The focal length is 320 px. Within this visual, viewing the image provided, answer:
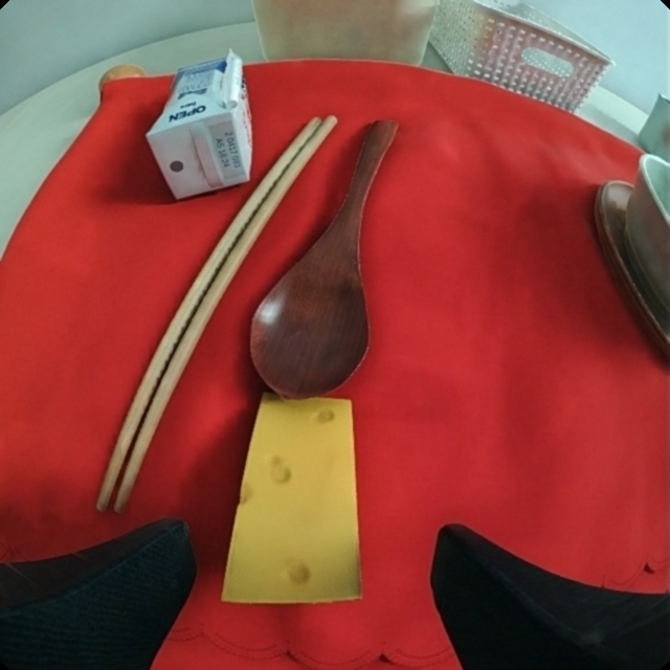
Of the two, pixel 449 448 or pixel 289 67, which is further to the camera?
pixel 289 67

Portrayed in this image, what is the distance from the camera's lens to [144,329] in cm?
12.4

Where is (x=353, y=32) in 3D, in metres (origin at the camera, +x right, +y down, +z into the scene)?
(0.015, -0.241, 0.176)

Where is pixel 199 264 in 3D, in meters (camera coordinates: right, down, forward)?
(-0.062, -0.032, 0.136)

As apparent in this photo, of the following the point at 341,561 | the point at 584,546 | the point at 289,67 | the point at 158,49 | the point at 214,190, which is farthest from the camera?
the point at 158,49

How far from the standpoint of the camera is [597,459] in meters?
0.102

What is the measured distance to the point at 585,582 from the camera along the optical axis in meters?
0.082

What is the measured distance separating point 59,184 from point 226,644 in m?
0.253

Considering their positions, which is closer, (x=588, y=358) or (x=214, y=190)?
(x=588, y=358)

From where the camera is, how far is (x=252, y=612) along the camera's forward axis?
8.3 cm

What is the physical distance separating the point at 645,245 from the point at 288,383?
0.665 ft

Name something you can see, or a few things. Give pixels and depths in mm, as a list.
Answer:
- brown plate (655, 327): 114 mm
- yellow cheese block (292, 528): 69 mm
- wooden chopstick (195, 293): 125 mm
- brown wooden spoon (294, 318): 123 mm

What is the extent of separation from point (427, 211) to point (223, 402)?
4.91 inches

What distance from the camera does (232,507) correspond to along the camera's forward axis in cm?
9.6

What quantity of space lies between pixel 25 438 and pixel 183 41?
1.652 feet

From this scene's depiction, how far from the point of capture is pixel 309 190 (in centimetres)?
14.6

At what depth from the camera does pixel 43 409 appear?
108 mm

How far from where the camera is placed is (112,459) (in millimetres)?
100
